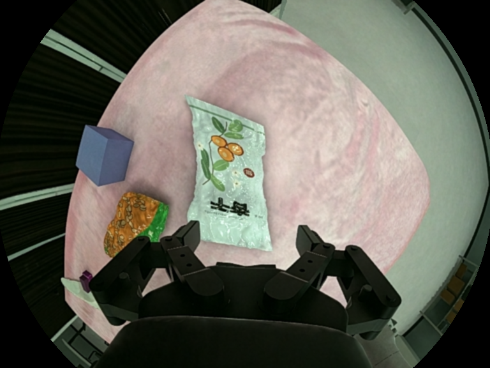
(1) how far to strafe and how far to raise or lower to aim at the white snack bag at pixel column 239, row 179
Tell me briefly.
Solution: I'd say 1.4 cm to the left and 3.6 cm up.
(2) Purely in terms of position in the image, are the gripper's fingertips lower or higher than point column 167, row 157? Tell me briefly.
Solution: The gripper's fingertips are lower in the image.
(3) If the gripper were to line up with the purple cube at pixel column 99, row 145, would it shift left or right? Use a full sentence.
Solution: For the purple cube at pixel column 99, row 145, it's left.
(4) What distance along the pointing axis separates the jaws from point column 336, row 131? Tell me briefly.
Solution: Roughly 11.7 cm ahead of the tips.
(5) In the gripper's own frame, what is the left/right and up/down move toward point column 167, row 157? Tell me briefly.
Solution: Just 13.4 cm to the left and 6.8 cm up.
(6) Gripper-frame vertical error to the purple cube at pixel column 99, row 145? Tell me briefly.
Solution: Move 9.2 cm up.
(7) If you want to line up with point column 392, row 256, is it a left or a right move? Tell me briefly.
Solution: Point column 392, row 256? right.
